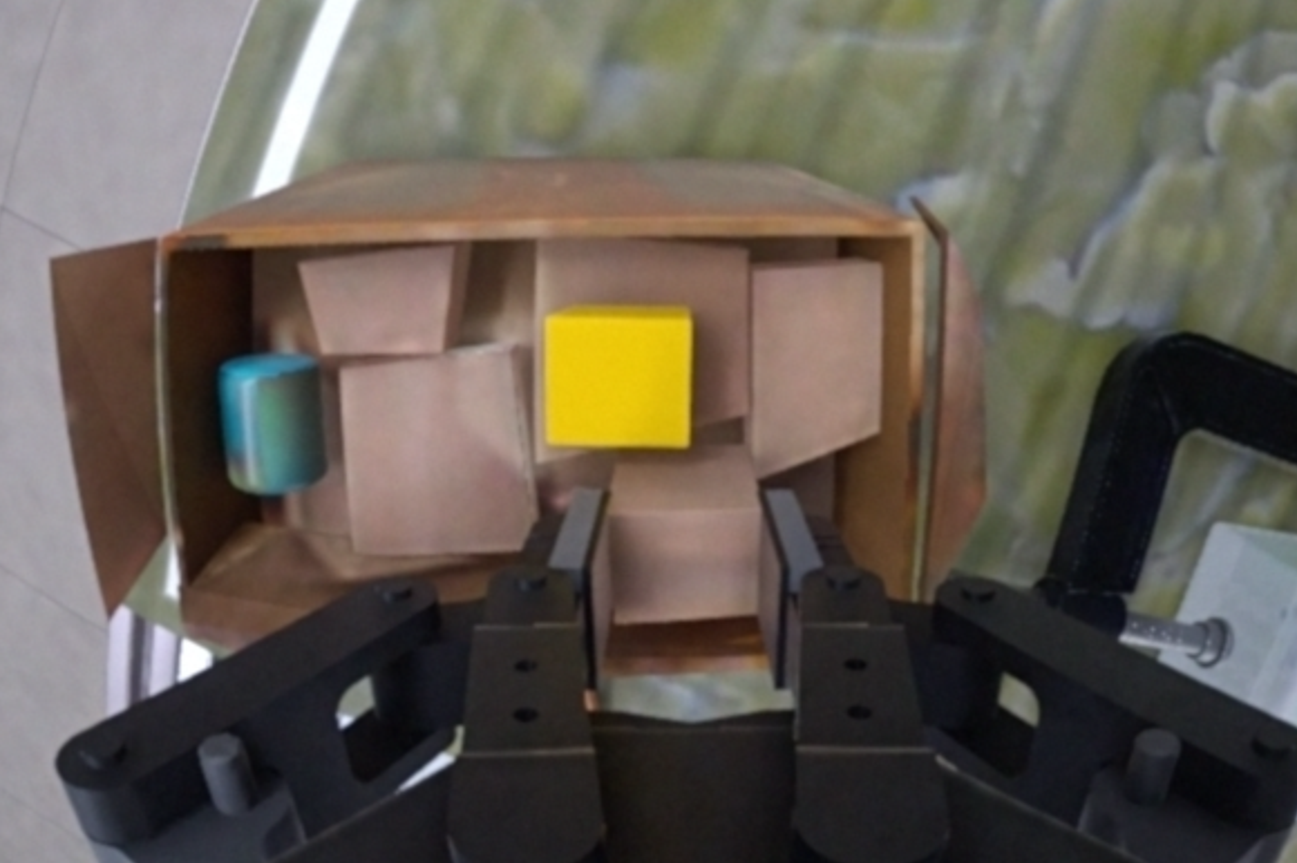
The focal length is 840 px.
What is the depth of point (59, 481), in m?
0.981
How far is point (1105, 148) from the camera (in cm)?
30.2
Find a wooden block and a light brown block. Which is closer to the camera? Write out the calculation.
Wooden block: at (390, 318), depth: about 16.8 cm
Light brown block: at (658, 568), depth: about 14.5 cm
Depths: 14.5 < 16.8
Answer: light brown block
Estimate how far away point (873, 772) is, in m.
0.061
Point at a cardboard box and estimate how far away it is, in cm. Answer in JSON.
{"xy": [253, 575], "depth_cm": 16.3}
